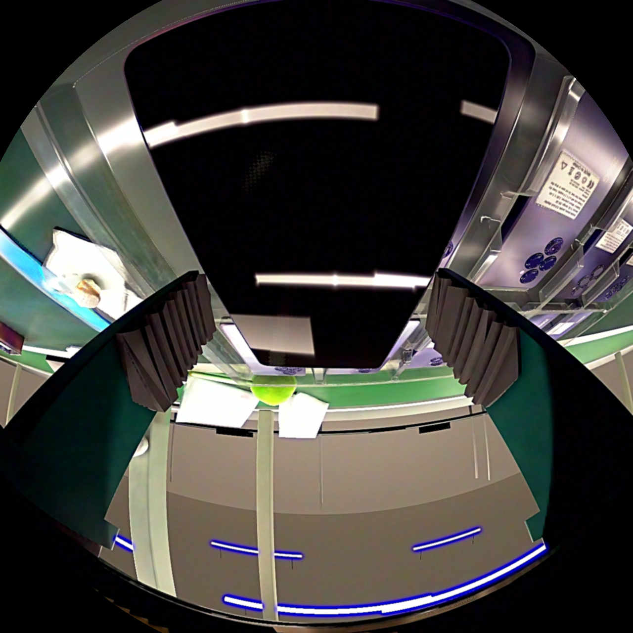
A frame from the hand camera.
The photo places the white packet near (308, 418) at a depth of 0.60 meters.
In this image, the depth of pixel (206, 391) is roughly 0.47 meters.
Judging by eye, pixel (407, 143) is 0.04 meters from the camera.
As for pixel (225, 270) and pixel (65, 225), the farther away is pixel (65, 225).
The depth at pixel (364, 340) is 0.12 meters.
